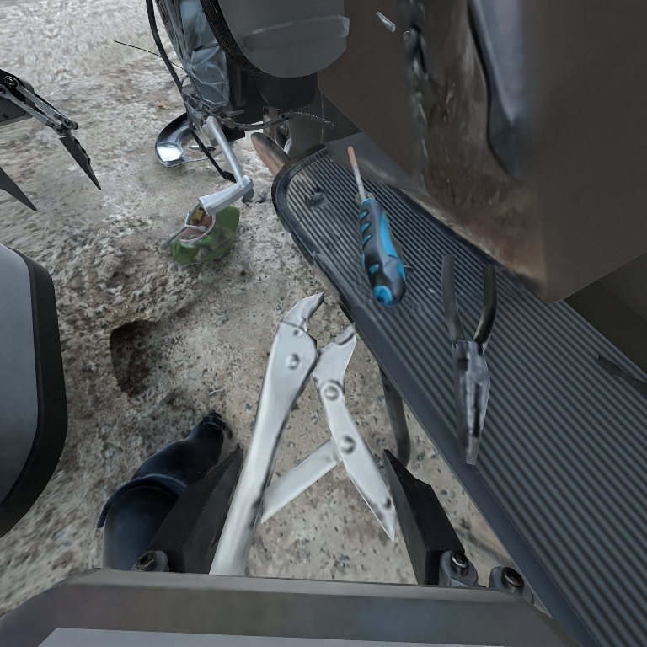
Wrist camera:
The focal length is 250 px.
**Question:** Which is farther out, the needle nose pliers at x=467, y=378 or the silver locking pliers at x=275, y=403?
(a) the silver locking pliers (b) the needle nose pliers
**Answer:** (b)

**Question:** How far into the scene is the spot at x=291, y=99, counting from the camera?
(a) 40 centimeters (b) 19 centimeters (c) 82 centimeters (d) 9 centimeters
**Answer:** (a)

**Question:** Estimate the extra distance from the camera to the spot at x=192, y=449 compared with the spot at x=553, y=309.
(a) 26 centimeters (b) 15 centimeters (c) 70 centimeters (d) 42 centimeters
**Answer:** (b)

